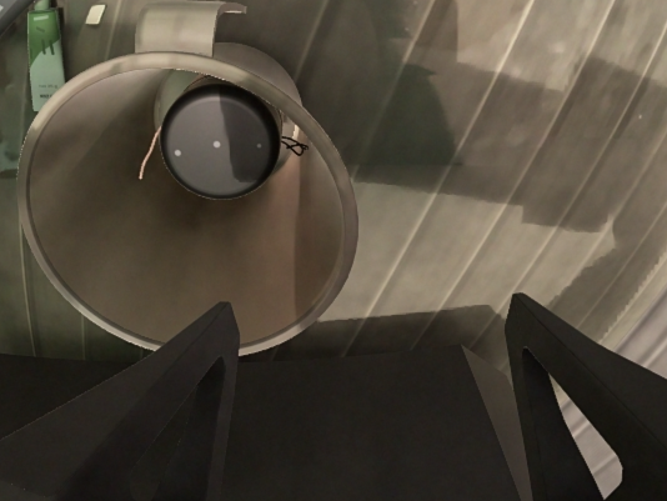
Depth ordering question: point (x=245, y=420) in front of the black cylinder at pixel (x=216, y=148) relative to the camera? no
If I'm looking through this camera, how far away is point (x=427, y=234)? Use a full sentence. The picture puts point (x=427, y=234) at a depth of 34.9 cm.
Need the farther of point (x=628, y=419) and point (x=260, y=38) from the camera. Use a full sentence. Between point (x=260, y=38) and point (x=628, y=419), the one that lies farther from the camera is point (x=260, y=38).
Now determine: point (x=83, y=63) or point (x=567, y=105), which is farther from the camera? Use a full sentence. When point (x=83, y=63) and point (x=567, y=105) are compared by camera distance, the farther is point (x=567, y=105).
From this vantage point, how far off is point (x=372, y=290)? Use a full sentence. The z-distance from the camera to point (x=372, y=290) is 37.9 cm.
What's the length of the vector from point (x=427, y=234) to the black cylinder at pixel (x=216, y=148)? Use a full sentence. A straight line from point (x=427, y=234) to the black cylinder at pixel (x=216, y=148) would be 19.7 cm long.
